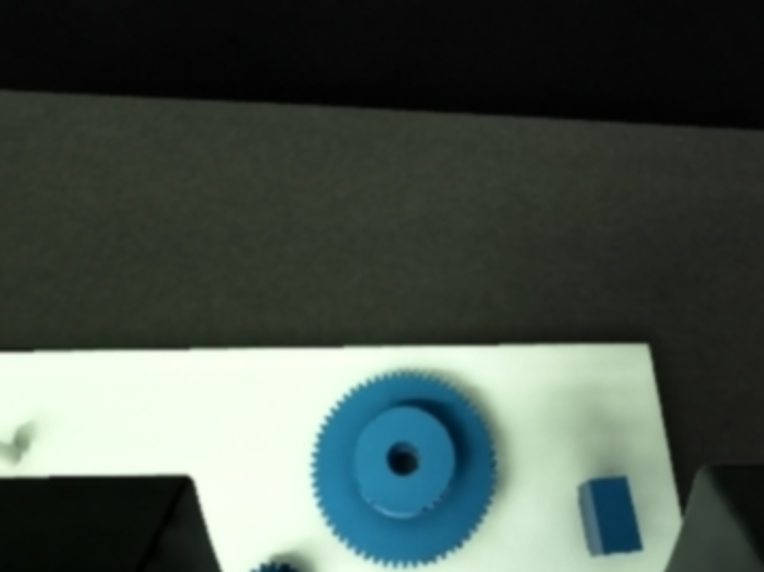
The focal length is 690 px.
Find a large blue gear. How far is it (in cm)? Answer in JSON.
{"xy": [344, 483], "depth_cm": 22.6}
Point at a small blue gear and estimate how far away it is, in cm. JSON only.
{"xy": [276, 570], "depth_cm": 21.3}
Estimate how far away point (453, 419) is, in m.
0.236
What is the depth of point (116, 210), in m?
0.294
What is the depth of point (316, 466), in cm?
22.8
